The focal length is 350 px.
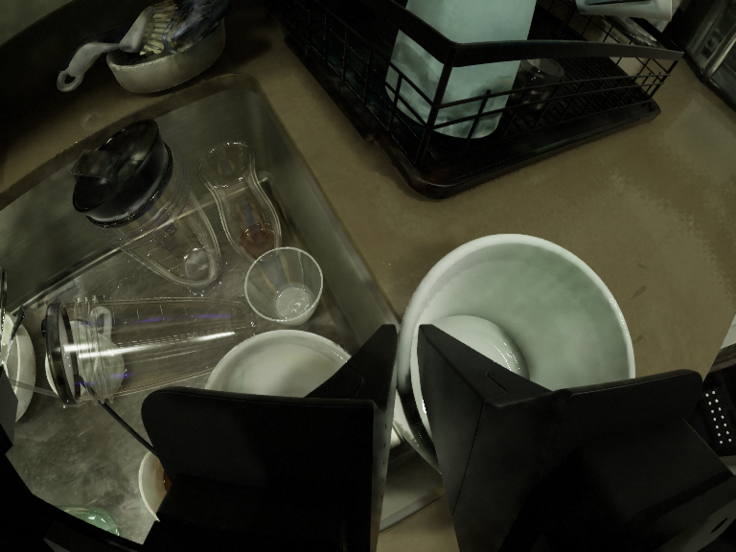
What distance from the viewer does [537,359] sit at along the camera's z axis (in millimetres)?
154

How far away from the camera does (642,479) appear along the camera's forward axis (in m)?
0.03

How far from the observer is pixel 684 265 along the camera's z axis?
0.838 ft

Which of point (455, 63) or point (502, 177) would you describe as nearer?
point (455, 63)

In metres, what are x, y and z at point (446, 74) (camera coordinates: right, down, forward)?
(0.041, -0.106, 0.162)

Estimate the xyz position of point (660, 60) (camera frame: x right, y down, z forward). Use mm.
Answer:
(671, -493, 501)

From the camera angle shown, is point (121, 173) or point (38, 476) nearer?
point (121, 173)

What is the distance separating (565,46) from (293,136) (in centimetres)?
21.4

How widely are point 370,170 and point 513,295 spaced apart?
0.15m

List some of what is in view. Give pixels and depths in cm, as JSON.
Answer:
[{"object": "clear blender jar", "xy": [153, 336], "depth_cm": 25.9}, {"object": "black dish rack", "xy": [337, 33], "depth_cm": 32.7}, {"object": "scrub brush", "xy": [122, 35], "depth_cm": 23.5}, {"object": "clear drinking glass", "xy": [225, 172], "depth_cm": 30.9}, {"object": "small glass", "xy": [283, 271], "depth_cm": 37.1}]

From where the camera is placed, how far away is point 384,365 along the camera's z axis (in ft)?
0.24

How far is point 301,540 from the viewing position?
3.2cm

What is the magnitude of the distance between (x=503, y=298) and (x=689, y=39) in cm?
116.0

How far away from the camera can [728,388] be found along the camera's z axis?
2.158 ft

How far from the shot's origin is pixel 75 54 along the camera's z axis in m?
0.22

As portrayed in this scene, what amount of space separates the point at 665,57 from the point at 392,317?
43.0cm

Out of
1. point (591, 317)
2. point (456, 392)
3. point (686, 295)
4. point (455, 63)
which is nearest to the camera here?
point (456, 392)

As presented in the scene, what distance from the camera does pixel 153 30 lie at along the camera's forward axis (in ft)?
0.82
